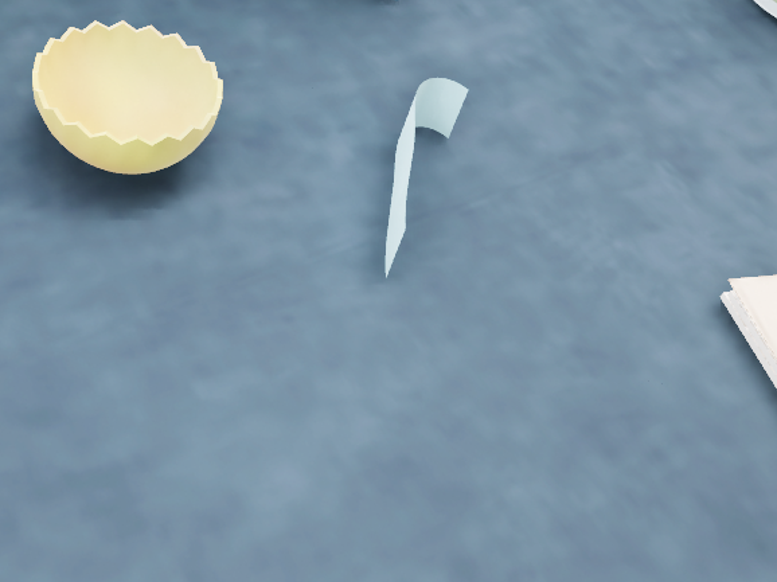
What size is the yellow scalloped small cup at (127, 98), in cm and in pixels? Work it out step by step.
Physical size: about 4.6 cm
Endpoints: (32, 80), (217, 115)
Size in the image = sqrt((217 - 32)^2 + (115 - 80)^2) = 188 px
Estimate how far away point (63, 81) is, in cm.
26.6
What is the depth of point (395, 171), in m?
0.286
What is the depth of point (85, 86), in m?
0.271
